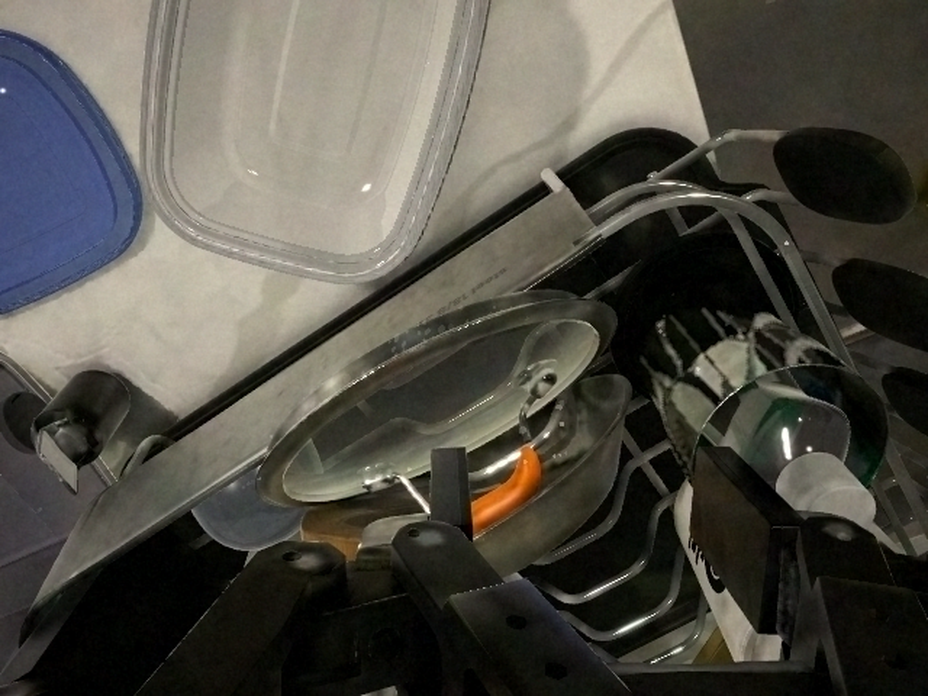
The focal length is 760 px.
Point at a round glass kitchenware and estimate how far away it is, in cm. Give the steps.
Location: (543, 348)
Edge pixels: (277, 505), (608, 306)
Size in pixels = sqrt((608 - 277)^2 + (505 - 306)^2) = 386 px
Physical size: about 14.5 cm
Distance from the camera = focal length * physical size / size in pixels = 760 * 14.5 / 386 = 28.5 cm
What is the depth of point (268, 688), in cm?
9.3
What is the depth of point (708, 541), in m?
0.157
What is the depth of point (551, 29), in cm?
34.7
